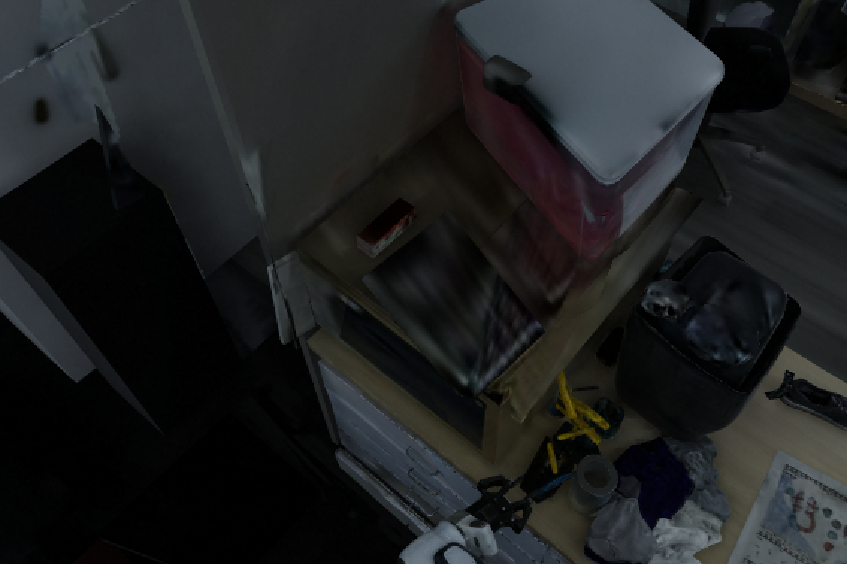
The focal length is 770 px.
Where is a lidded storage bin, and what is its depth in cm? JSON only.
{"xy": [634, 109], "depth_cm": 160.4}
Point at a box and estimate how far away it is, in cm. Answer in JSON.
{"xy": [523, 242], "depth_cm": 178.6}
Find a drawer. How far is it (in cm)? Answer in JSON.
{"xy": [354, 417], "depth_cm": 216.4}
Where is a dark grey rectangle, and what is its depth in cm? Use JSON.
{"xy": [439, 321], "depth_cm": 165.8}
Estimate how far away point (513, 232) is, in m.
1.803
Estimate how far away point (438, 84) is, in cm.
197.0
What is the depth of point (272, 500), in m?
2.593
